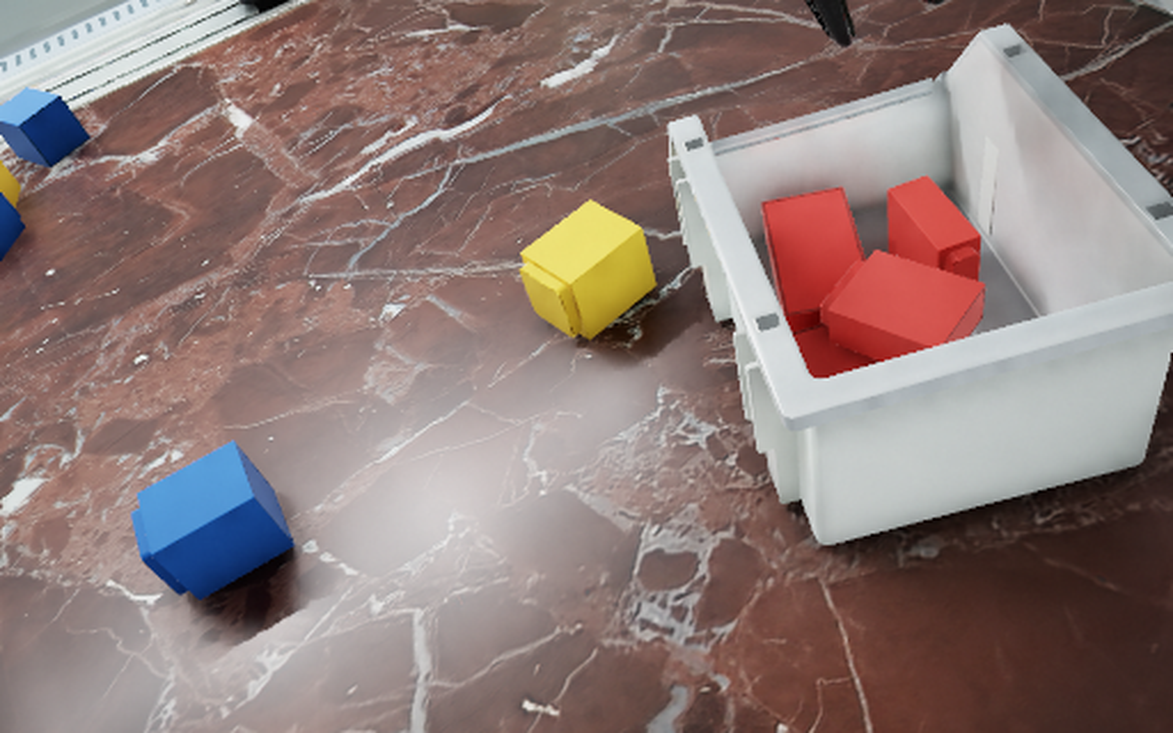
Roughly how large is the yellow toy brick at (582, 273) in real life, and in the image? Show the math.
Actual size: about 5.5 cm
Edge pixels: (536, 311), (641, 227)
Size in the image = sqrt((641 - 536)^2 + (311 - 227)^2) = 134 px
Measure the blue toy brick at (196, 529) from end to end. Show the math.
Actual size: about 5.2 cm
Edge pixels: (142, 560), (272, 488)
Size in the image = sqrt((272 - 142)^2 + (560 - 488)^2) = 149 px
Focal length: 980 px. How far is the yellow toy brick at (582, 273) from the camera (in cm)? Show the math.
Depth = focal length * actual size / size in the image = 980 * 5.5 / 134 = 40.2 cm
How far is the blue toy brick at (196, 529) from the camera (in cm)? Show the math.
Depth = focal length * actual size / size in the image = 980 * 5.2 / 149 = 34.2 cm
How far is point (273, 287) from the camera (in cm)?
46.7
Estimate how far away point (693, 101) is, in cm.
48.8
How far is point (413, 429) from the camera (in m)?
0.385
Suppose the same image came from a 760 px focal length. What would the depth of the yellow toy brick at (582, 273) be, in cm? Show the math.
Depth = focal length * actual size / size in the image = 760 * 5.5 / 134 = 31.2 cm
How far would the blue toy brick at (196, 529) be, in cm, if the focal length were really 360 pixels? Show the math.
Depth = focal length * actual size / size in the image = 360 * 5.2 / 149 = 12.6 cm
